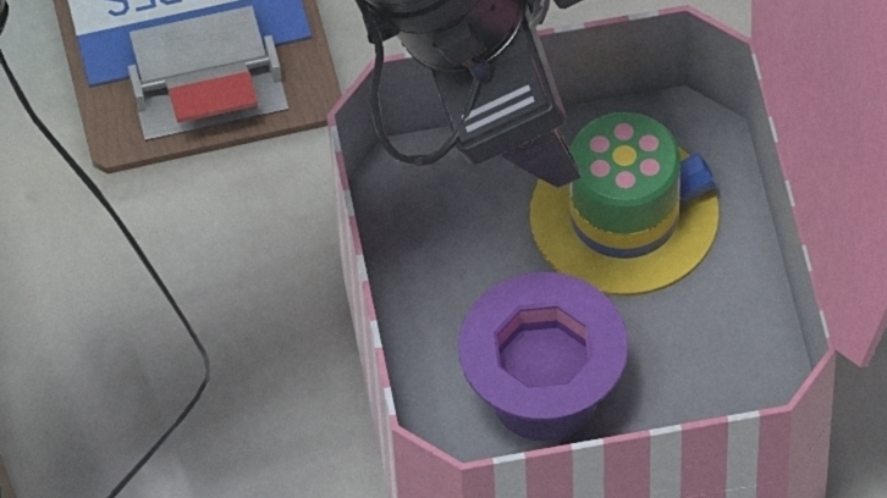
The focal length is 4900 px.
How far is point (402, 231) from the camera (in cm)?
227.8
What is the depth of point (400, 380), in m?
2.236
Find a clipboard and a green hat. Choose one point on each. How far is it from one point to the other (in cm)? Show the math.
Clipboard: pixel (242, 81), depth: about 237.1 cm
Green hat: pixel (623, 191), depth: about 222.8 cm
Offset in the image plane: about 19.2 cm
Depth offset = 237.1 - 222.8 = 14.3 cm
Total distance = sqrt(offset in the image plane^2 + depth offset^2) = sqrt(19.2^2 + 14.3^2) = 23.9 cm
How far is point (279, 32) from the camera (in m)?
2.415
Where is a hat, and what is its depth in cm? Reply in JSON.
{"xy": [576, 339], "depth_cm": 221.7}
